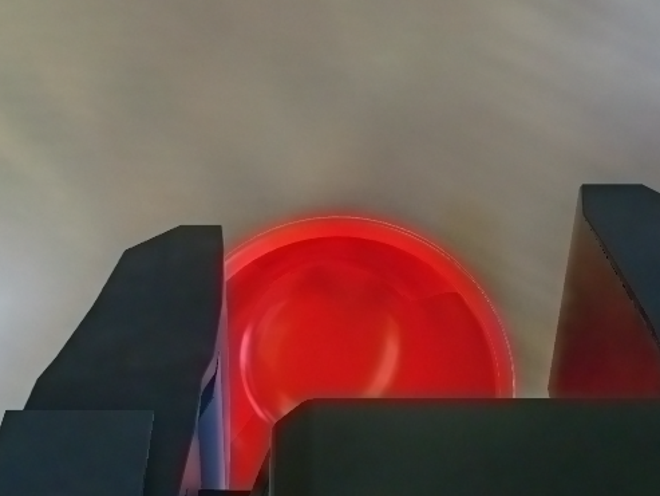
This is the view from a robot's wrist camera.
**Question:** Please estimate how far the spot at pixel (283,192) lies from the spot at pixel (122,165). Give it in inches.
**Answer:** 1.0 inches

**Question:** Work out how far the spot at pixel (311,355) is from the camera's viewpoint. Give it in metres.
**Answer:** 0.184 metres

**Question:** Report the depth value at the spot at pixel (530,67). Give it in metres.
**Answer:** 0.191 metres

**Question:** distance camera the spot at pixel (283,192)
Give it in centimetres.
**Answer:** 19.0 centimetres

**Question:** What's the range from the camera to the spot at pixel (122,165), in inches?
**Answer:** 7.4 inches

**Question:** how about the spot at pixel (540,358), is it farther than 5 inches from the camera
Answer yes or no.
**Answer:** Yes

